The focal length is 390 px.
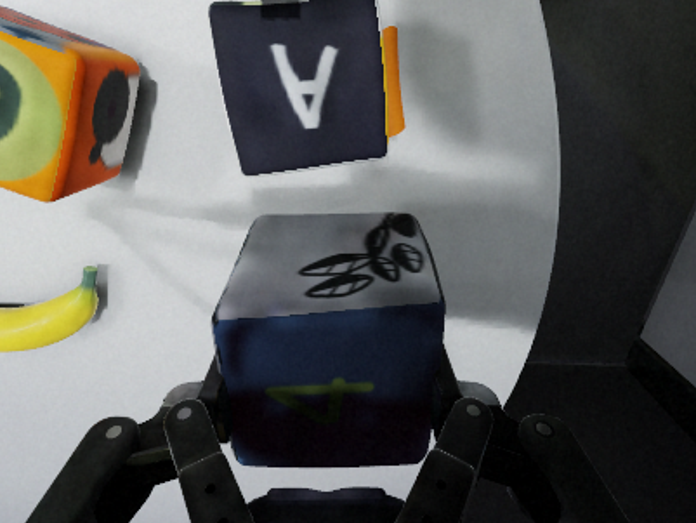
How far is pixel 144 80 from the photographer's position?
0.245 metres

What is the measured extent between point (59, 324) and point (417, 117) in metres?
0.302

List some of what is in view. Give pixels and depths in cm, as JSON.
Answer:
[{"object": "orange number cube", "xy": [44, 122], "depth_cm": 18.0}, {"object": "patterned cube", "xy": [339, 391], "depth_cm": 13.6}]

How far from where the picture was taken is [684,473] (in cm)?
99.1

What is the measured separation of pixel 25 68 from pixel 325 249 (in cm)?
15.9

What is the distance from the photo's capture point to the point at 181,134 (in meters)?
0.261

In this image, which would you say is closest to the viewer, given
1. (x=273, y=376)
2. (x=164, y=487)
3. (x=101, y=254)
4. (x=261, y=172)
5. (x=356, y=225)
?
(x=273, y=376)

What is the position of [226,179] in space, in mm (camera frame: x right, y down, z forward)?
(-87, -58, 277)

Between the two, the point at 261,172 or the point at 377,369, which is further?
the point at 261,172

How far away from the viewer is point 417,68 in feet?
0.809

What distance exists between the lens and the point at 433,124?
10.35 inches

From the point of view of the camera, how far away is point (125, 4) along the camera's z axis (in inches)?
8.87

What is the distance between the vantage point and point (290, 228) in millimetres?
170

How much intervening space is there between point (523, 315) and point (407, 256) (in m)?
0.233

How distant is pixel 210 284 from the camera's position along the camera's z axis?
0.316 m

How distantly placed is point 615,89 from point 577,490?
3.683ft

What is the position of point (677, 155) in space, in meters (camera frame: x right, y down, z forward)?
(0.842, -0.272, 1.020)

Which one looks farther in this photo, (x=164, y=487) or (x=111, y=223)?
(x=164, y=487)
